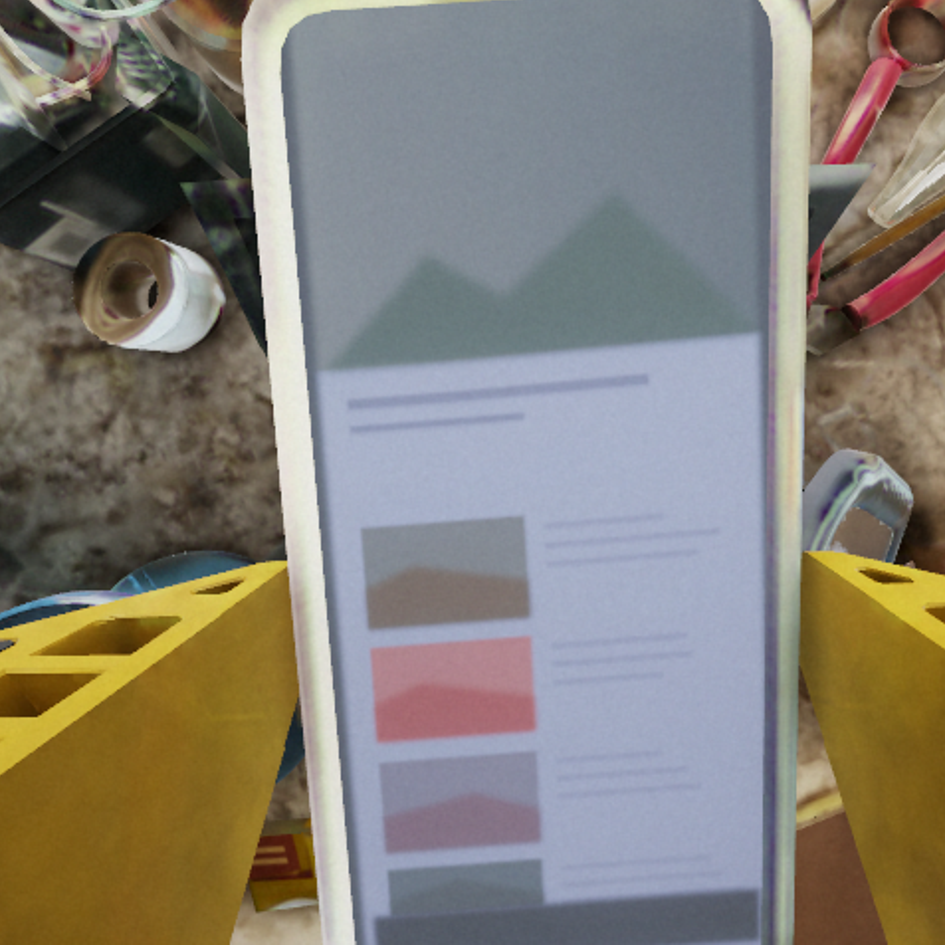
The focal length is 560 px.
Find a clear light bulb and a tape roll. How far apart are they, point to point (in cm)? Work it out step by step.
Clear light bulb: at (940, 149), depth ≈ 25.6 cm
Tape roll: at (187, 286), depth ≈ 25.6 cm
Offset across the image ≈ 35.0 cm
Depth offset = 25.6 − 25.6 = 0.0 cm
Distance = √(offset across the image² + depth offset²) = √(35.0² + 0.0²) = 35.0 cm
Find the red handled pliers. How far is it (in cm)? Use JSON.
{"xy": [912, 276], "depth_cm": 26.9}
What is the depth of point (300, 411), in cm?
8.4
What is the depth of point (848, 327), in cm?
27.8
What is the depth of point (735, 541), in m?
0.09
